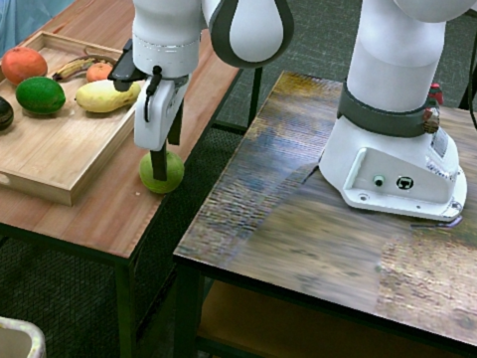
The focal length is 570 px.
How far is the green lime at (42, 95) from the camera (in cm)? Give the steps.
Real span ≈ 8.1 cm
Edge pixels: (16, 95), (64, 95)
Span in the image = 64 − 16 = 48 px
Depth = focal length × real span / span in the image = 570 × 8.1 / 48 = 96.2 cm
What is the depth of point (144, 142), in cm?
75.2
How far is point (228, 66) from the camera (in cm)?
125.5
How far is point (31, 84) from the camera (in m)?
0.993
